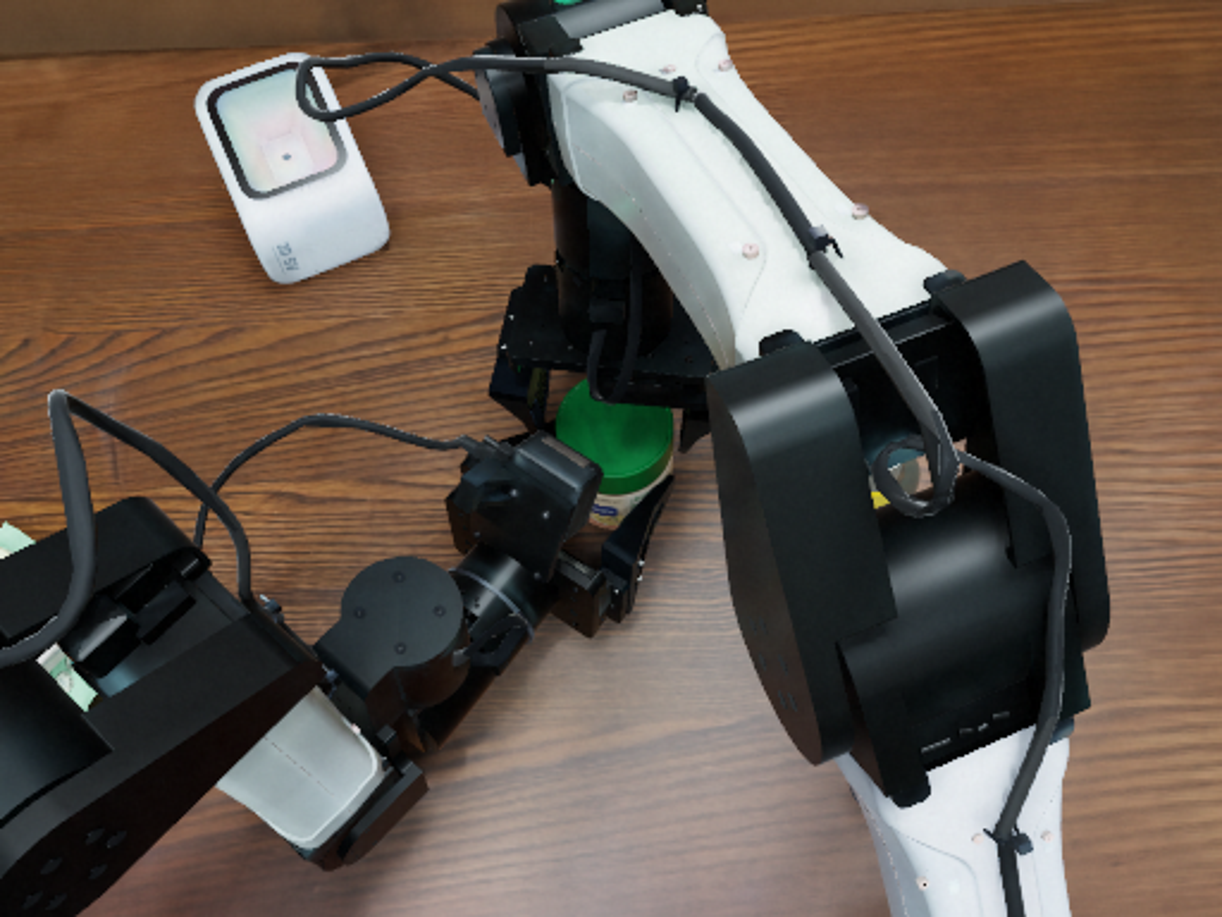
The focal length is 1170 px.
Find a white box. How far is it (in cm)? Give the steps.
Position in the image: (328, 216)
Opposite edges: (249, 67), (335, 266)
Span in the image = √((335 − 249)² + (266 − 67)²) = 217 px
Actual span ≈ 13.9 cm
Distance = focal length × actual span ÷ span in the image = 1170 × 13.9 ÷ 217 = 74.9 cm
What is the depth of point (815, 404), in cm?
28.2
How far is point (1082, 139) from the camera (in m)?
0.839
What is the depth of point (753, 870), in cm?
63.4
